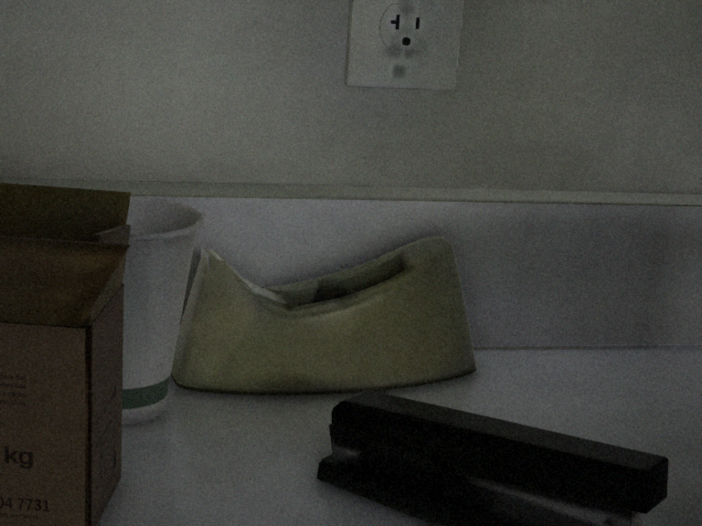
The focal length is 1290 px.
The image puts the tape dispenser located at x=307, y=325 at a depth of 0.739 m.
Looking at the spot at pixel x=473, y=259 and the black stapler located at x=526, y=462, the one further back is the spot at pixel x=473, y=259.
Between the spot at pixel x=608, y=122 and the spot at pixel x=267, y=364, the greater distance from the camera belongs to the spot at pixel x=608, y=122.
In this image, the depth of the spot at pixel x=318, y=257 is roughly 0.797 m.
